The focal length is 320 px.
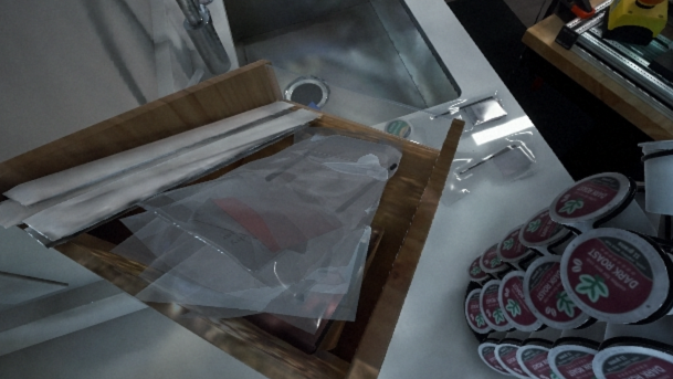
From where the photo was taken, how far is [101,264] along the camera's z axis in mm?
113

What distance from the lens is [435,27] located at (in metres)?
0.707

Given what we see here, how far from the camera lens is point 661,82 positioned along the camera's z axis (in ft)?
1.898

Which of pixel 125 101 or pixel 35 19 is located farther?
pixel 125 101

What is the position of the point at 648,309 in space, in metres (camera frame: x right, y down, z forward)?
(0.151, 0.058, 0.156)

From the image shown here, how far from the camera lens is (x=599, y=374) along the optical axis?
195mm

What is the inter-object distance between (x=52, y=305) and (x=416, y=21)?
826 mm

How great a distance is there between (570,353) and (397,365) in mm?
260

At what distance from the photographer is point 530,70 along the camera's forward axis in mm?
803

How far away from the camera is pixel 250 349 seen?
9.7cm

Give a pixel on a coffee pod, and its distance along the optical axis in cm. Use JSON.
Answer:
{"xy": [593, 198], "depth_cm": 21.7}

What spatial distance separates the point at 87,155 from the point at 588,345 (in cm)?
32.8

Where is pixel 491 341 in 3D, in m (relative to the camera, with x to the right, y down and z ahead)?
(0.187, 0.184, 0.387)

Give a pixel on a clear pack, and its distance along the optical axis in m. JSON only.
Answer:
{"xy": [330, 293], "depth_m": 0.100}

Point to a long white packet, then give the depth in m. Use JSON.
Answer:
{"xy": [46, 192], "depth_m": 0.130}

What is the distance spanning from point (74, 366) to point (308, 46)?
89.1cm

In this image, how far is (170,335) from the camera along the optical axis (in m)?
0.485

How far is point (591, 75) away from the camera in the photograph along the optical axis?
644mm

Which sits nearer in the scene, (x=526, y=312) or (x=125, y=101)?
(x=526, y=312)
